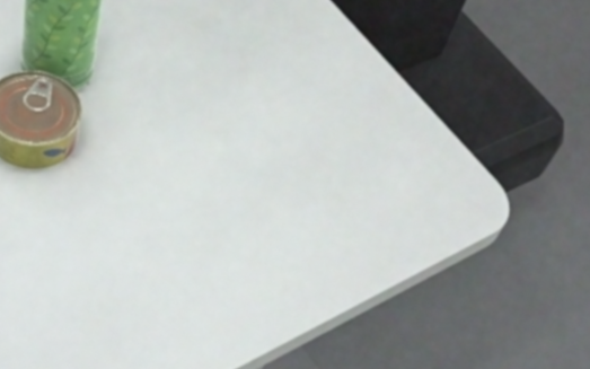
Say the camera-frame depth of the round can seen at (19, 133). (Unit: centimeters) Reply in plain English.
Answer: Relative to the camera, the round can seen at (19, 133) sits at a depth of 92.2 centimetres.
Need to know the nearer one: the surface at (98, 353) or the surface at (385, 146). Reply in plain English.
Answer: For the surface at (98, 353) versus the surface at (385, 146), closer to the camera is the surface at (98, 353).
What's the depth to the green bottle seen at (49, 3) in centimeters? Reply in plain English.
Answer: From the lens, the green bottle seen at (49, 3) is about 91.6 centimetres away.
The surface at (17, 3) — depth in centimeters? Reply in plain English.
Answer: The depth of the surface at (17, 3) is 104.7 centimetres.
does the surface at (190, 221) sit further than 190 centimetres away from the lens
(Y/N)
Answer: N
